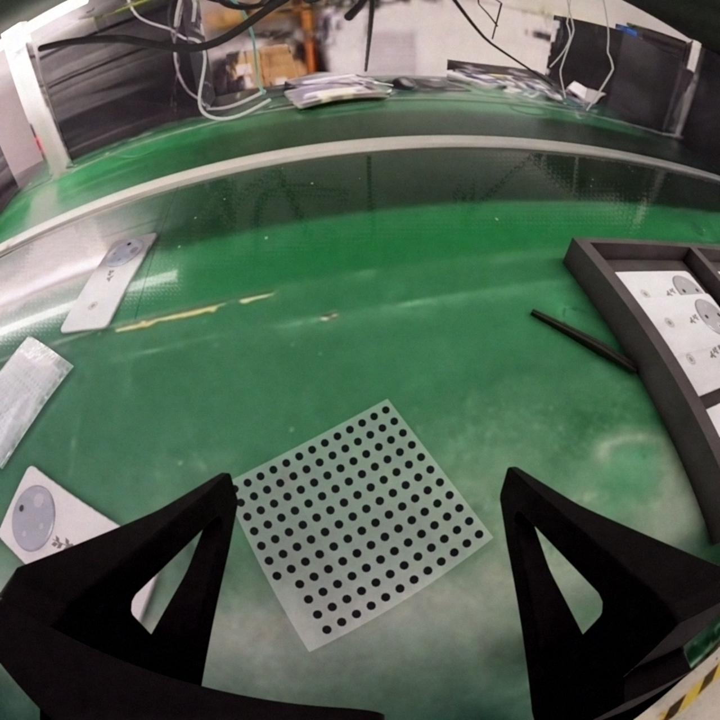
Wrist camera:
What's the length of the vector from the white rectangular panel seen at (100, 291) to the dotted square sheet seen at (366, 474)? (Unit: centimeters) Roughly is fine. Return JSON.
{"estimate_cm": 34}

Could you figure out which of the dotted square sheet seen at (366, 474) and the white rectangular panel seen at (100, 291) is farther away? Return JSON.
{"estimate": "white rectangular panel"}

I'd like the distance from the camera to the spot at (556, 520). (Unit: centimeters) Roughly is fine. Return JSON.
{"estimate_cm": 7}

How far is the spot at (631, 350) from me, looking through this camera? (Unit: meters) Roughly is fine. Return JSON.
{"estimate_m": 0.26}

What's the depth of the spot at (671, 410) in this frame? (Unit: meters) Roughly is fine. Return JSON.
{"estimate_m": 0.22}

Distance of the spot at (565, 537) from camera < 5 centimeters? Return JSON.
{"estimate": false}

